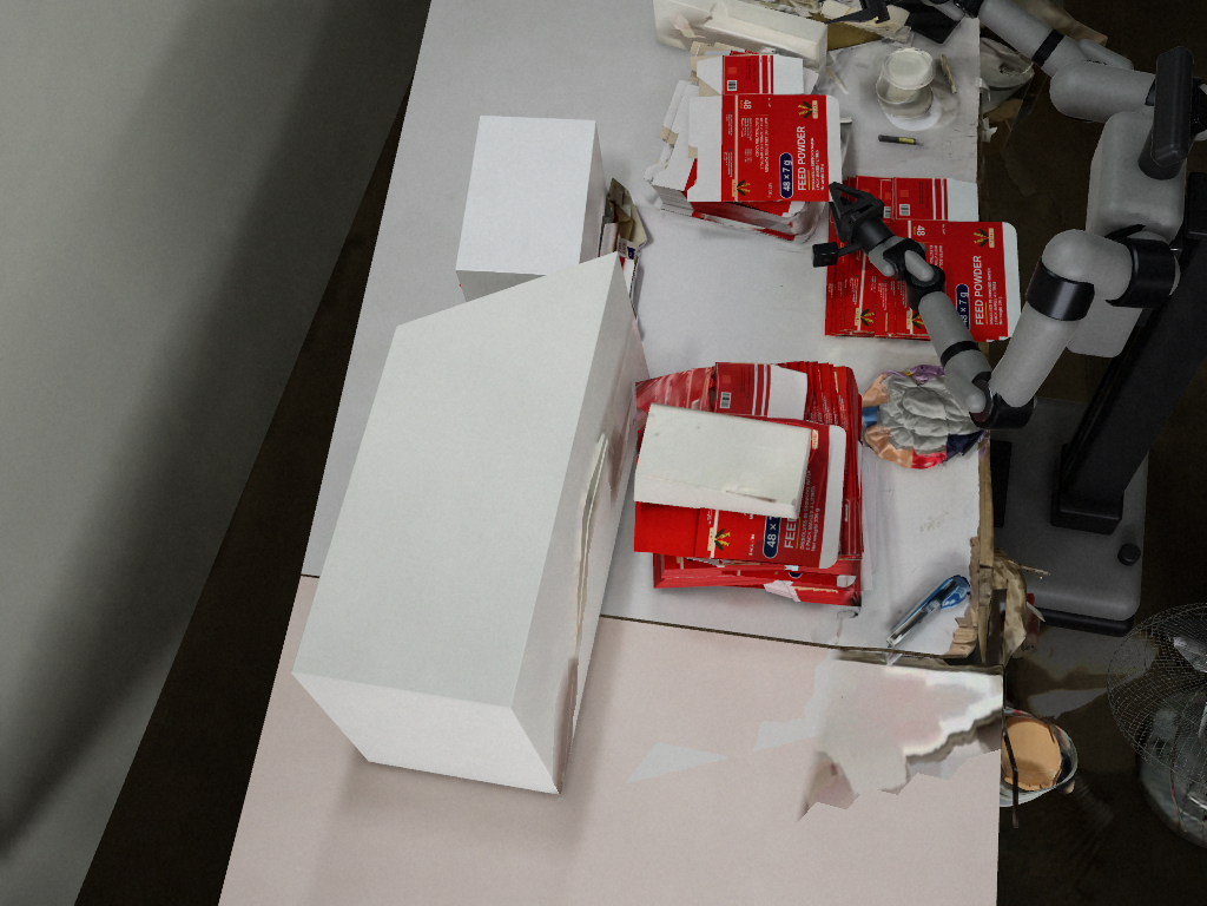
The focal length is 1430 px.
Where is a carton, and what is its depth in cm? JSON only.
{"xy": [717, 537], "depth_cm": 213.2}
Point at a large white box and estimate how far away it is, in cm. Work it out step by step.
Location: (441, 547)
Edge pixels: (418, 770), (522, 283)
Span in pixels = sqrt((522 - 418)^2 + (770 - 283)^2) = 498 px
Physical span ≈ 73.5 cm
Distance from the camera = focal length * physical span / span in pixels = 1430 * 73.5 / 498 = 211.1 cm
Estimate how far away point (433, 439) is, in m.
2.037
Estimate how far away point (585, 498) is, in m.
2.104
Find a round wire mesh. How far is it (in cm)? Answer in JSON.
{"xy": [1160, 743], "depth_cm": 290.4}
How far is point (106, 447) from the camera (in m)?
2.718
